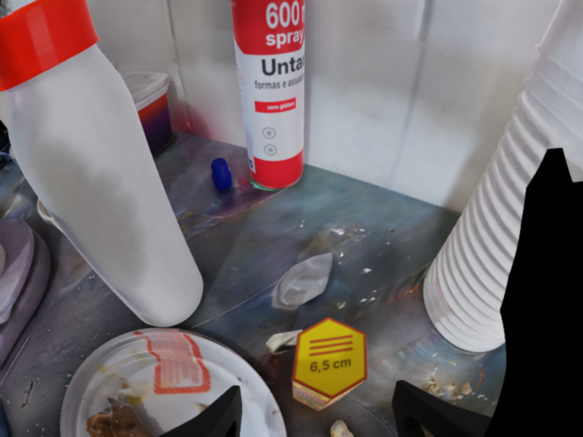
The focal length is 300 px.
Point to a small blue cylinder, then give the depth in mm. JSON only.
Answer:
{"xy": [222, 180], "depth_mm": 305}

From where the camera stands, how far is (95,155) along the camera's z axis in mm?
100

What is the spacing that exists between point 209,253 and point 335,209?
130 mm

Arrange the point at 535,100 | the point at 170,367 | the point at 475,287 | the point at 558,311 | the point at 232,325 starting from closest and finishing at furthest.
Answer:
1. the point at 558,311
2. the point at 535,100
3. the point at 475,287
4. the point at 170,367
5. the point at 232,325

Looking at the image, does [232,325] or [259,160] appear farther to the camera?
[259,160]

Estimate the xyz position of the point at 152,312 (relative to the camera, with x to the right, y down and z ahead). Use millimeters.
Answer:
(-98, 66, 186)

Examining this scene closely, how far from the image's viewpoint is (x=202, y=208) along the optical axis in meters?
0.298

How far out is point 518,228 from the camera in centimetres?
12.1

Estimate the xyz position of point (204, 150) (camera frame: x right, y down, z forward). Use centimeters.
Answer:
(-11.3, -8.8, 36.8)

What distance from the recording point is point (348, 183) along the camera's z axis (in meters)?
0.322

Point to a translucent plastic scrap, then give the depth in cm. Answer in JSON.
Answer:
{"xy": [299, 287], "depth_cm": 23.2}

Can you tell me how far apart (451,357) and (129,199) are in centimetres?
24.2

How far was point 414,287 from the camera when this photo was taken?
0.235m

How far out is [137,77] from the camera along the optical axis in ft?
1.093

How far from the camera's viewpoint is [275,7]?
0.176 meters

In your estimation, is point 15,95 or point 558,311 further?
point 15,95

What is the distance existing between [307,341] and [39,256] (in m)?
0.283

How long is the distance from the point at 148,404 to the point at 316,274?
0.168m

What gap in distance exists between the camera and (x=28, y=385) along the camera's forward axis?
0.158 m
